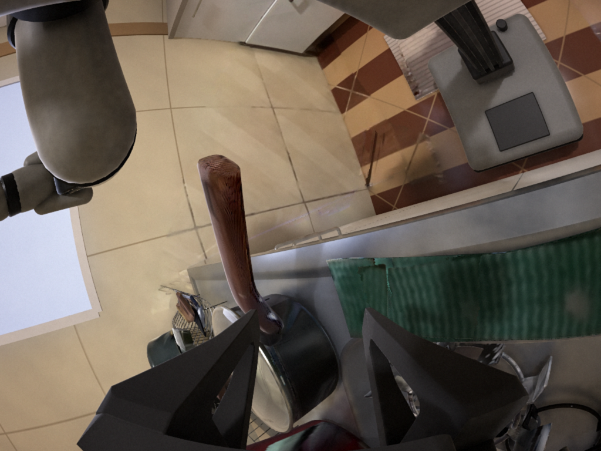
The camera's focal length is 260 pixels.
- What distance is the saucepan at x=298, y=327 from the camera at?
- roughly 271 millimeters
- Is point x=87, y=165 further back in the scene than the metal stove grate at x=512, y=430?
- nope
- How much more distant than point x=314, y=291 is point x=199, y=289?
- roughly 443 millimeters
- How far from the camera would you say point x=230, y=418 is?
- roughly 76 millimeters
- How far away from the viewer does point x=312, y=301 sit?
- roughly 297 millimeters
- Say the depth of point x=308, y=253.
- roughly 273 millimeters
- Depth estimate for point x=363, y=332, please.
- roughly 110 millimeters
